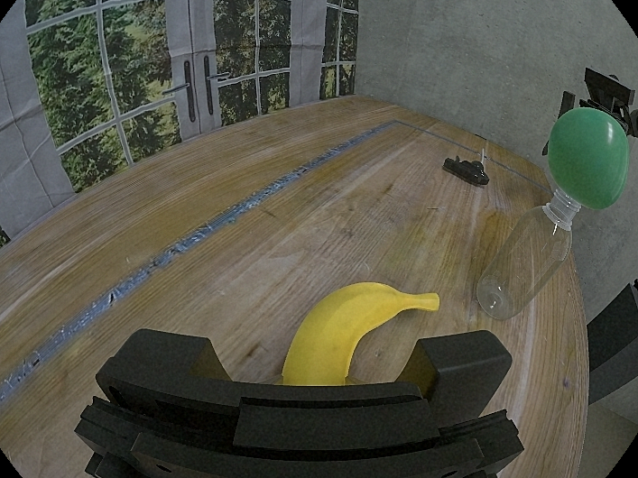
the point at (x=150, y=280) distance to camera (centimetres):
21.2
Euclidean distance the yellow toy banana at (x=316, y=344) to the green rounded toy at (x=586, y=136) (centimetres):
21.2
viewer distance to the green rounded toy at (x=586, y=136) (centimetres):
9.2
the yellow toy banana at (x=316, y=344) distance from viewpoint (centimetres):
13.6
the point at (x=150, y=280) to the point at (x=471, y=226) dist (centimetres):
39.5
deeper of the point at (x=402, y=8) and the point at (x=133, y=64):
point at (x=402, y=8)
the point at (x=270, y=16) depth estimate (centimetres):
43.9
